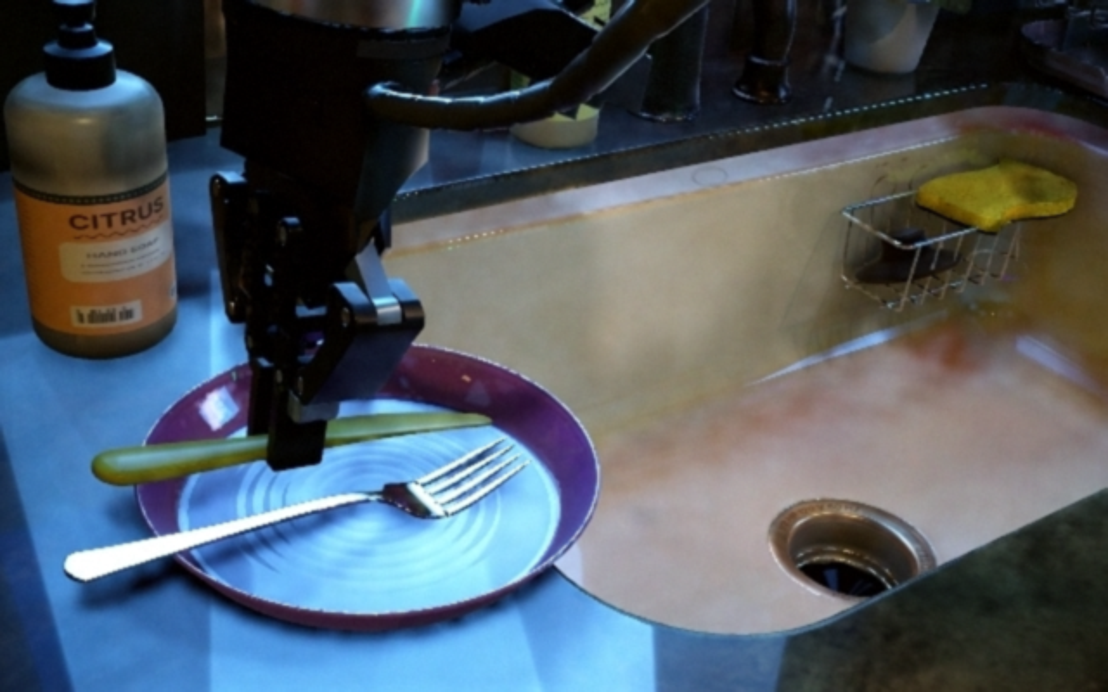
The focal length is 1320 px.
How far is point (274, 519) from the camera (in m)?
0.491
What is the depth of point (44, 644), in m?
0.459
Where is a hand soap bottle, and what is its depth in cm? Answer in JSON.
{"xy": [87, 215], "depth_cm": 57.2}
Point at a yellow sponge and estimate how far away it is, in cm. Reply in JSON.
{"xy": [966, 201], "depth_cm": 102.1}
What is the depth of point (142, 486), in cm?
50.8
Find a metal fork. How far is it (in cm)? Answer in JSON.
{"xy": [109, 563], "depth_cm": 45.4}
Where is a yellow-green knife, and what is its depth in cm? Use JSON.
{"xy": [206, 452], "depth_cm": 49.9}
